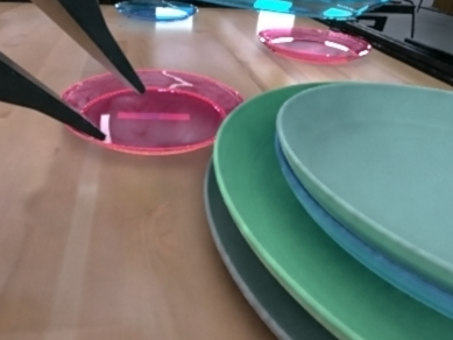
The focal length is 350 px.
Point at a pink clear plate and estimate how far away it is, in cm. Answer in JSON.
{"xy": [334, 48], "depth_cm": 52.3}
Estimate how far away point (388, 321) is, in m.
0.14
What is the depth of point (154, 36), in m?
0.54
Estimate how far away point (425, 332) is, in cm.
13.5
